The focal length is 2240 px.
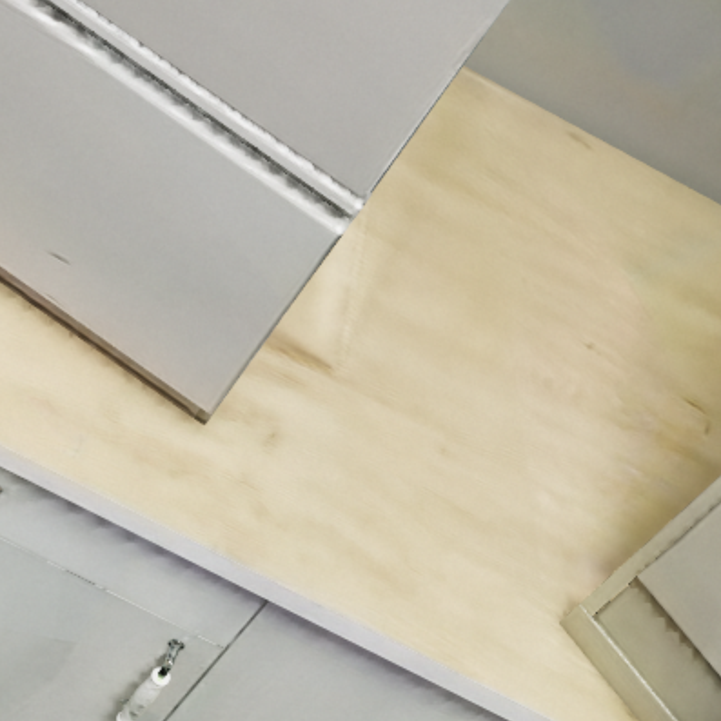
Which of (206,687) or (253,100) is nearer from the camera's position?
(253,100)

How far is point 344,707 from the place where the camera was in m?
1.965

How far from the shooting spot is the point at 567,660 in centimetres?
189.1

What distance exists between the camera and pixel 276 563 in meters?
1.822

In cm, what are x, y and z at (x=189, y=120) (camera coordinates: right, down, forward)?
(-12.3, -17.3, 160.9)

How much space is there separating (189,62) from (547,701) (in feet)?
2.075

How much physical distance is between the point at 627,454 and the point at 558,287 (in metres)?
0.179

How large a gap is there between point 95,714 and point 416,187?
0.572 metres

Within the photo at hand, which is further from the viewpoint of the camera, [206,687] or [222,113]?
[206,687]

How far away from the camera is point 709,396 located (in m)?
2.116

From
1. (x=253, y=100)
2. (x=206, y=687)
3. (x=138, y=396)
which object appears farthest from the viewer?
(x=206, y=687)

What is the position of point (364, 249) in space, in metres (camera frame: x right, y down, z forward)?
(0.003, -0.101, 2.035)

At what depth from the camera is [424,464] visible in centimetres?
193.6

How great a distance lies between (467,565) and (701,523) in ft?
0.814

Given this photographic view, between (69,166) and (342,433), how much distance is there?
1.213 ft

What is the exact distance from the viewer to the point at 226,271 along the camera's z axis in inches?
66.63

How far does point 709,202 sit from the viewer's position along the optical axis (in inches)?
88.84

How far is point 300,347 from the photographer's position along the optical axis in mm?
1946

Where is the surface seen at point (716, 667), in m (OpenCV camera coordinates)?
(0.280, 0.241, 1.782)

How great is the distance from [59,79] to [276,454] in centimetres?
40.4

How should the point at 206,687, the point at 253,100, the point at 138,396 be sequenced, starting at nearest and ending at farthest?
the point at 253,100, the point at 138,396, the point at 206,687

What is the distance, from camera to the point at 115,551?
187.6 centimetres

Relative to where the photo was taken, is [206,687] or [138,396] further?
[206,687]
